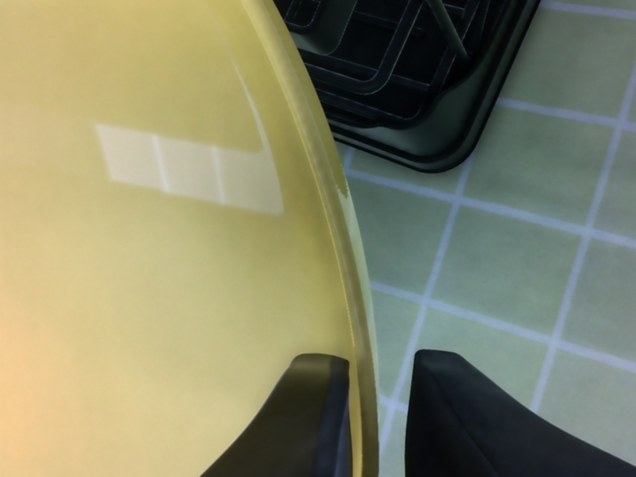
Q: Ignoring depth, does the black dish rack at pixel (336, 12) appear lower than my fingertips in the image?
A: no
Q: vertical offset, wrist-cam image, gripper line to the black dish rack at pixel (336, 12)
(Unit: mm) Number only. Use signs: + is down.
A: -46
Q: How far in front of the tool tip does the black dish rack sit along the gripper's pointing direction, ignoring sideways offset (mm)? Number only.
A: 96
